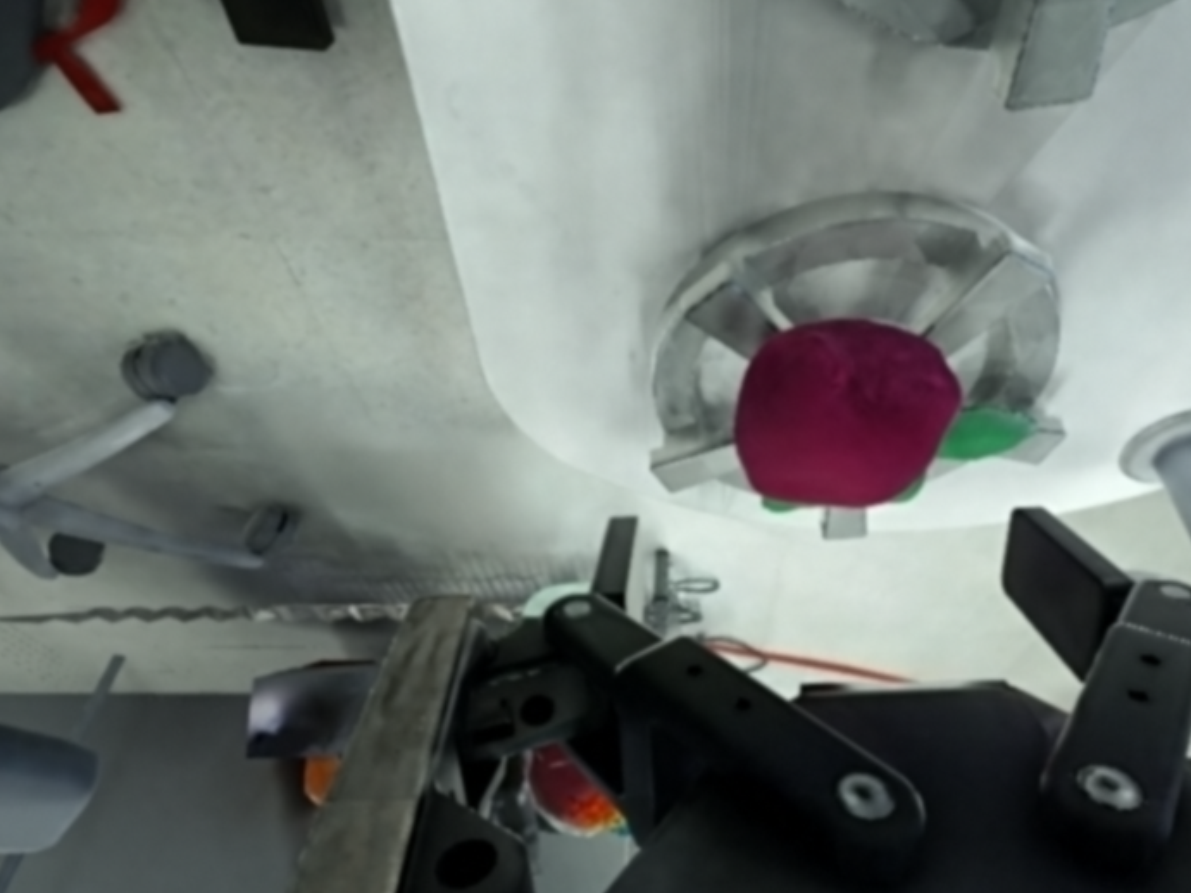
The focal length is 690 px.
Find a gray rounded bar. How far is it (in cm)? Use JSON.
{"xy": [9, 790], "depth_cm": 61.8}
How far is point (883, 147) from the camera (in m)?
0.175
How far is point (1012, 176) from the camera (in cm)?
18.2
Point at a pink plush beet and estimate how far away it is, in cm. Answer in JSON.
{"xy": [797, 440], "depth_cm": 15.5}
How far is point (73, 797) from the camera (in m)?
0.657
